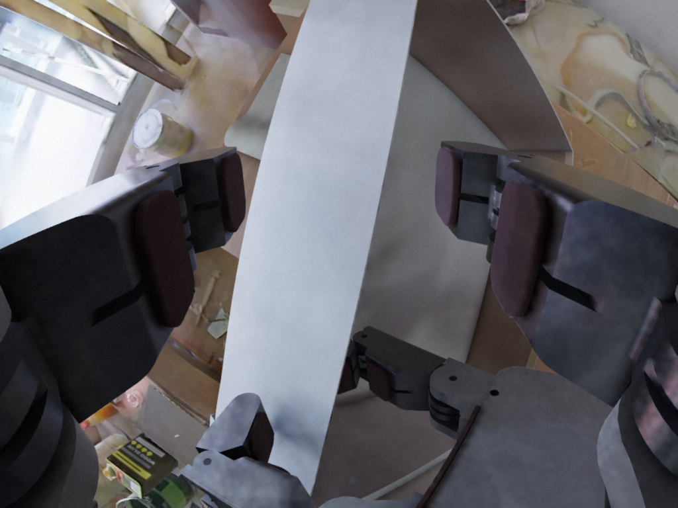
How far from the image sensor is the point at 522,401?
0.144 meters

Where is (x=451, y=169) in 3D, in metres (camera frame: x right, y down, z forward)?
(0.041, -0.031, 0.112)

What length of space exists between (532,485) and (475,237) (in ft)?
0.359

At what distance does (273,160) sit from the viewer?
0.823 ft

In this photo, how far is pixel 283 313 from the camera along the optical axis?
209 millimetres

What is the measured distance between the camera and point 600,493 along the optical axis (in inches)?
3.05

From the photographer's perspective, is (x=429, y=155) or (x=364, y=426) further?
(x=429, y=155)

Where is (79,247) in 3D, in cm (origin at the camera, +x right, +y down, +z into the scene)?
(-4.3, -0.1, 4.2)

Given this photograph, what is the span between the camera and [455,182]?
0.364 ft

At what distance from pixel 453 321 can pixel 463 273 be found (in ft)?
0.259

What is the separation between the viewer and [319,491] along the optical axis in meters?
0.201

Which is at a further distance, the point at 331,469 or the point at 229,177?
the point at 331,469

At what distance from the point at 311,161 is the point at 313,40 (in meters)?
0.126

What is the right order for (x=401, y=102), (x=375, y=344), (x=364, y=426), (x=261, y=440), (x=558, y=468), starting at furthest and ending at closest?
(x=401, y=102)
(x=364, y=426)
(x=375, y=344)
(x=261, y=440)
(x=558, y=468)

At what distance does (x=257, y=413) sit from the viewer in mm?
178

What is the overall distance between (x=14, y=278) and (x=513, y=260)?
0.310 feet

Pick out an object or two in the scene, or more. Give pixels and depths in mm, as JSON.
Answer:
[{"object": "paint tin", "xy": [165, 131], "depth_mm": 1085}]

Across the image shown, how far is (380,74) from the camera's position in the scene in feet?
0.558
